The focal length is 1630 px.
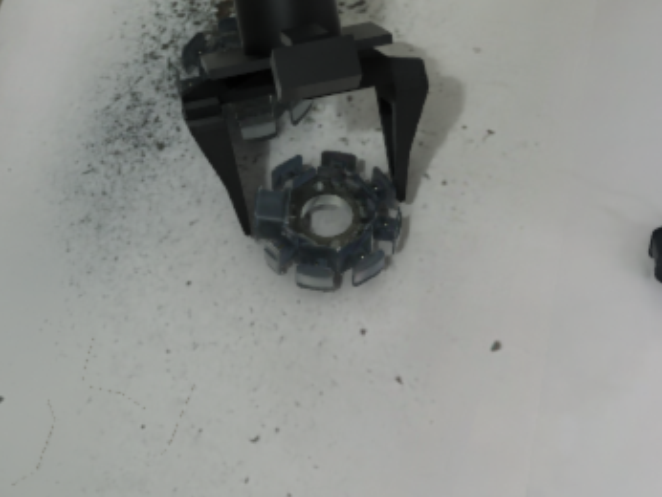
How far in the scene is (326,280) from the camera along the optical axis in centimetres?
91.8

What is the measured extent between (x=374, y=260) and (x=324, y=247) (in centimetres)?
2.9

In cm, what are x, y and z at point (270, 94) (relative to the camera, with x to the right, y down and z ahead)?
(-3.5, -8.8, 94.1)

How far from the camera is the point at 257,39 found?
90.1cm

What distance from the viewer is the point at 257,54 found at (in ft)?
2.968

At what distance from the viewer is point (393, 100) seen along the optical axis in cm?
91.6

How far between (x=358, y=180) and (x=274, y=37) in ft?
0.339

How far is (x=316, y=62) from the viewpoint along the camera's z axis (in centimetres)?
82.7

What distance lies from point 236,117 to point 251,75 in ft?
0.194

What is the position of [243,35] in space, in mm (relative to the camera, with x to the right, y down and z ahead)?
(-48, -118, 910)

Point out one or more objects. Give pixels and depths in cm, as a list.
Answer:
- dark ring [339, 190]: 95.0 cm

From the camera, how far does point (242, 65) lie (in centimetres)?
89.0

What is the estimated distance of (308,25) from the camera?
0.876m

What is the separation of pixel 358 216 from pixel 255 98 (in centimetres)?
10.2

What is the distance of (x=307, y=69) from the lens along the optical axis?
2.710ft
